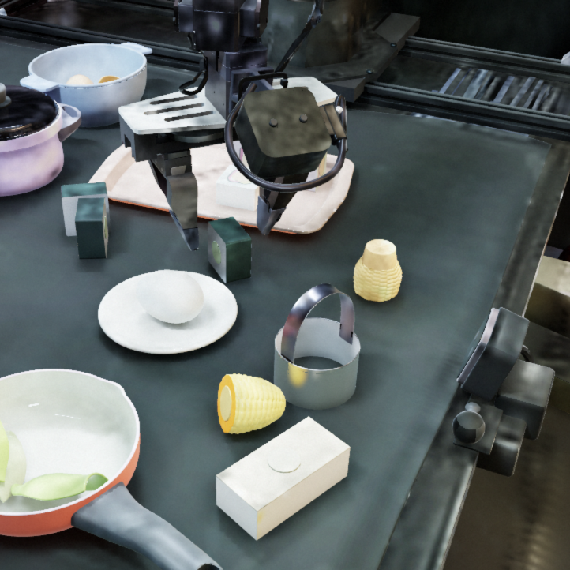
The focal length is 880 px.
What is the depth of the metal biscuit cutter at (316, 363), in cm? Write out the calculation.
Real span ≈ 8.1 cm
Edge pixels: (315, 409), (319, 285)
Span in pixels = √((319 - 315)² + (409 - 285)²) = 124 px
Distance from the camera = focal length · real span / span in pixels = 880 · 8.1 / 124 = 57.5 cm
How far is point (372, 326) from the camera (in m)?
0.638
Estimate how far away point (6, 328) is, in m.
0.626
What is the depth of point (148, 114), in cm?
59.4
